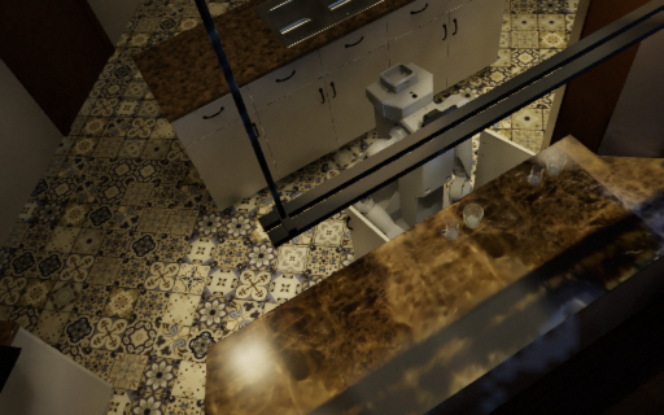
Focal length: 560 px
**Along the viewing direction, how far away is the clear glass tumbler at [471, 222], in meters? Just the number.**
2.25

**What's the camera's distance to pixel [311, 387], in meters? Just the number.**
2.03

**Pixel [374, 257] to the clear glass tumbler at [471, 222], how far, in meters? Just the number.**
0.42

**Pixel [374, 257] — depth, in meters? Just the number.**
2.29

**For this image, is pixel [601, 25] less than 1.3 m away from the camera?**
no

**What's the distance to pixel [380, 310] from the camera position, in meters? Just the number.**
2.16

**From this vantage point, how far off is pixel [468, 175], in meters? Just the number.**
2.77

